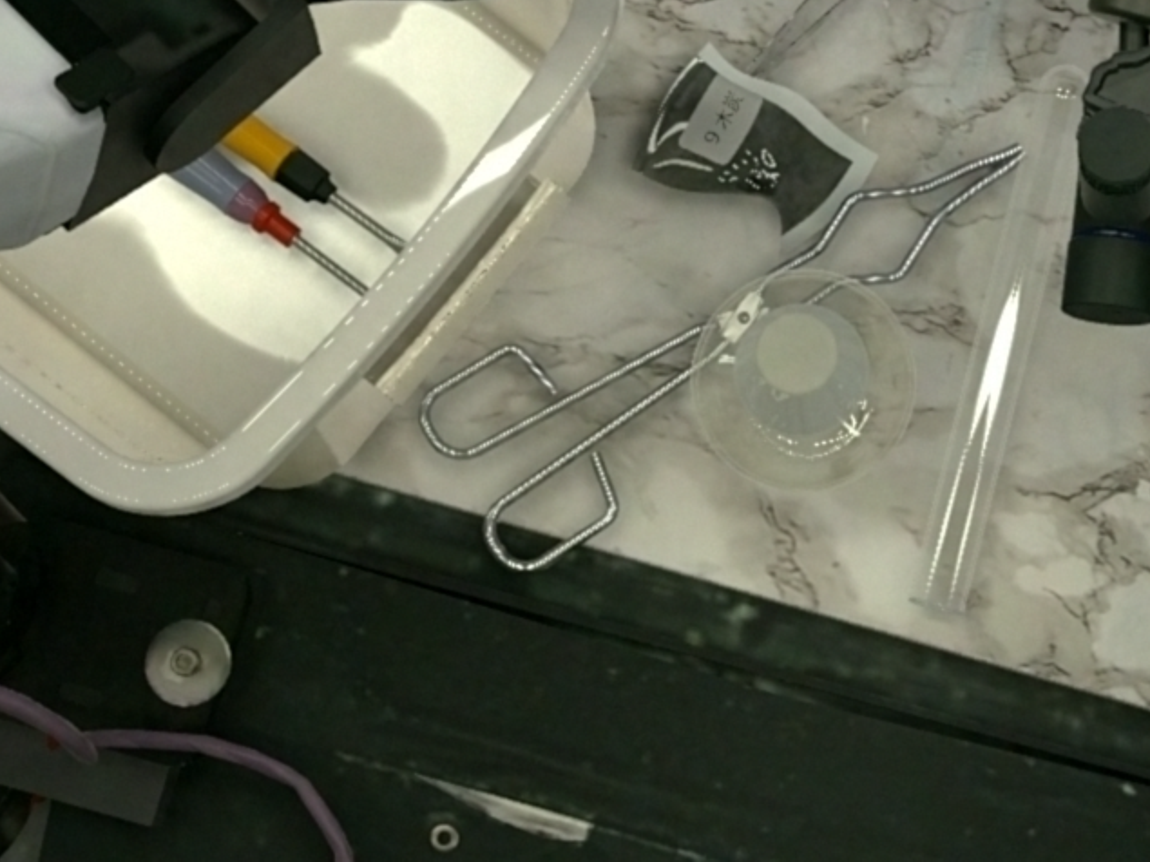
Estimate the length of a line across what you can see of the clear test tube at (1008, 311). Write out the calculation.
Real size ≈ 19.9 cm
Edge pixels: (934, 610), (1071, 65)
Apparent size = √((1071 - 934)² + (610 - 65)²) = 562 px
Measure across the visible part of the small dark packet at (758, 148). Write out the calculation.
Real size ≈ 4.4 cm
Edge pixels: (732, 193), (793, 91)
Apparent size = √((793 - 732)² + (193 - 91)²) = 119 px
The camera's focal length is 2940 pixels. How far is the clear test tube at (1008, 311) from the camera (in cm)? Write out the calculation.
Depth = focal length · real size / apparent size = 2940 · 19.9 / 562 = 104.1 cm
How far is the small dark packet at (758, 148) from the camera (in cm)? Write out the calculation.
Depth = focal length · real size / apparent size = 2940 · 4.4 / 119 = 108.7 cm
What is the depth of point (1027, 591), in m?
1.032
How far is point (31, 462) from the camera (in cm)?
104.9
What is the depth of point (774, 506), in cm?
104.0
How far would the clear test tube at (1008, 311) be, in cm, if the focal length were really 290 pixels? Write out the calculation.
Depth = focal length · real size / apparent size = 290 · 19.9 / 562 = 10.3 cm
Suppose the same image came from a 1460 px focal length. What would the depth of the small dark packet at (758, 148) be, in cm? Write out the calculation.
Depth = focal length · real size / apparent size = 1460 · 4.4 / 119 = 54.0 cm
